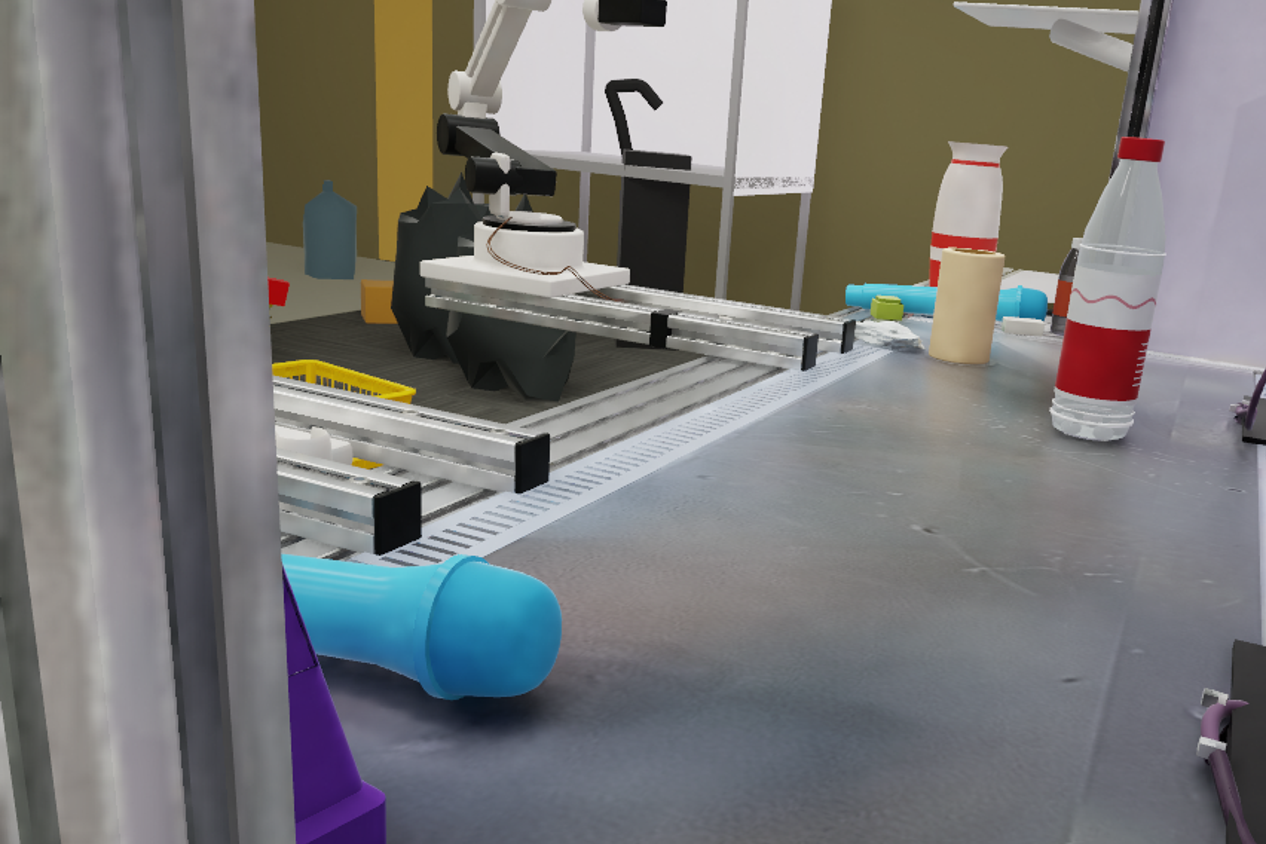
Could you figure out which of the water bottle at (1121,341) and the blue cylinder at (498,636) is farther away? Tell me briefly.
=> The water bottle is further away.
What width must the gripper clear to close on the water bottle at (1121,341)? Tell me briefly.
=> That'd be about 6.0 cm.
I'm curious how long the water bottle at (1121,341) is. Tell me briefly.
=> Best guess, 21.4 cm.
